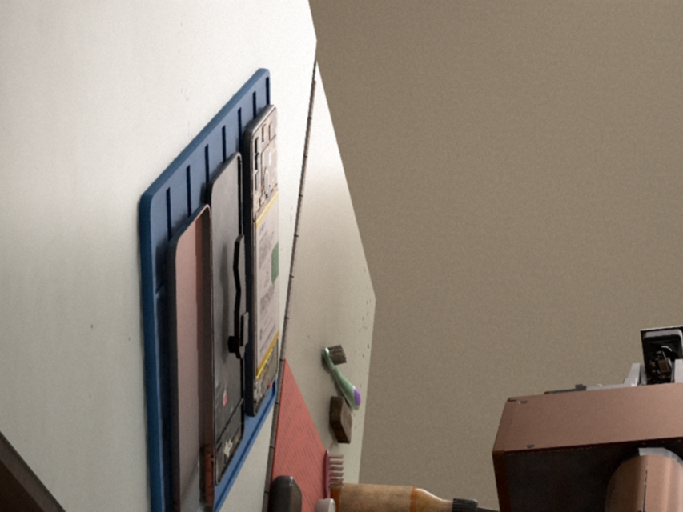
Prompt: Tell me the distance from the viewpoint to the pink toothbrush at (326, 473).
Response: 1.38 m

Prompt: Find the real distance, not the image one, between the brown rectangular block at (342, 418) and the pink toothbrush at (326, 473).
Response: 0.06 m

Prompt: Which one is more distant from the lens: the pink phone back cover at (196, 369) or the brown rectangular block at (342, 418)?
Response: the brown rectangular block

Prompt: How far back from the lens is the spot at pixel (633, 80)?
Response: 2.63 m

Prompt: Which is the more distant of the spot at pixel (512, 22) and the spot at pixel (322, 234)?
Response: the spot at pixel (512, 22)

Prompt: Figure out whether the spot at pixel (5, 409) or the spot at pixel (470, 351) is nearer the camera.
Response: the spot at pixel (5, 409)

